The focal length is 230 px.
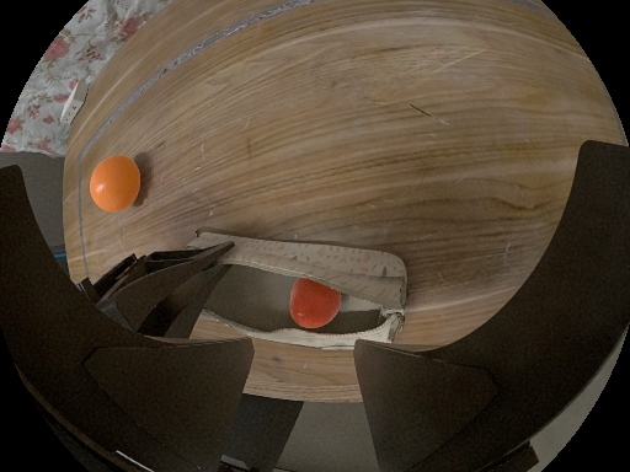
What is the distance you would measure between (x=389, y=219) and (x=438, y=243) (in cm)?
4.7

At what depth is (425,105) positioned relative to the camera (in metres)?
0.156

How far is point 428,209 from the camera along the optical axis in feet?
0.541

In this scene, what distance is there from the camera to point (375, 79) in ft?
0.535

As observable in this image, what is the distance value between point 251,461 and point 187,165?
548 mm

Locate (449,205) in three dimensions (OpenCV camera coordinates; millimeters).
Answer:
(110, -25, 160)

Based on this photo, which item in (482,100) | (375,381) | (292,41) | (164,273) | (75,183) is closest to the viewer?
(375,381)

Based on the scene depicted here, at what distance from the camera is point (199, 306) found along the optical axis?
138 mm

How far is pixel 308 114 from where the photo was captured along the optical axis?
181mm

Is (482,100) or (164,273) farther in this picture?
(482,100)

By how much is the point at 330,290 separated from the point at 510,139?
8.35 inches

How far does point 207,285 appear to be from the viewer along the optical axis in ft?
0.486

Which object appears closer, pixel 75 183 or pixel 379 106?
pixel 379 106

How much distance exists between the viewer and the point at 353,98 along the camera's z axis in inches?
6.69

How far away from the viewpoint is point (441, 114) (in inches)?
6.04

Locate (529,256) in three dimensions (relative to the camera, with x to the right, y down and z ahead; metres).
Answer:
(0.201, 0.019, 0.142)

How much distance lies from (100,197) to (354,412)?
1598 mm
